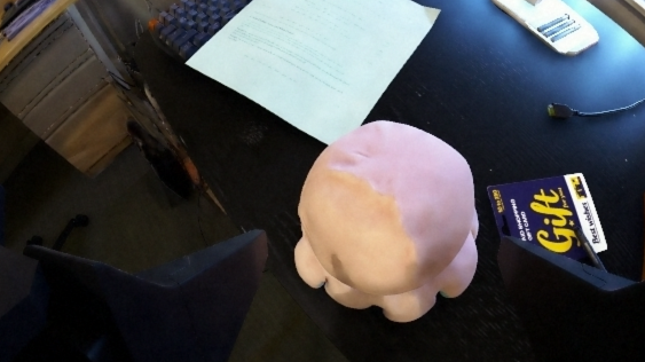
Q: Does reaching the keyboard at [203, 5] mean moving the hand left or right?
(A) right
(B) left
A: (B)
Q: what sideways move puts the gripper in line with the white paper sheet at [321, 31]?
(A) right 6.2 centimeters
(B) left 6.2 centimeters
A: (B)
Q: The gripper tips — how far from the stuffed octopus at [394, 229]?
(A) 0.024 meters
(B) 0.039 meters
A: (B)
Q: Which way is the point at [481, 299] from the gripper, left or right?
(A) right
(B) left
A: (A)
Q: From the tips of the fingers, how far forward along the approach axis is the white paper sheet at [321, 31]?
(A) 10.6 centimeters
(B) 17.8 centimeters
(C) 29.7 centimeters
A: (C)
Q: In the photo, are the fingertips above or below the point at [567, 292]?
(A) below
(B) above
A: (B)
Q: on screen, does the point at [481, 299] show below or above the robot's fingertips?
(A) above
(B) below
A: (B)
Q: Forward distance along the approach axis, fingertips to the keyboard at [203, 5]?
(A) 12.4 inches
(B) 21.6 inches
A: (A)
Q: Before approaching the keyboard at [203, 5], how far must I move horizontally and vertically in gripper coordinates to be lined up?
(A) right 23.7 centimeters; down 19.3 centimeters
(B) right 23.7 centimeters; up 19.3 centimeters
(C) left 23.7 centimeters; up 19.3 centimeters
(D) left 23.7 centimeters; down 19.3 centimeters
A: (C)
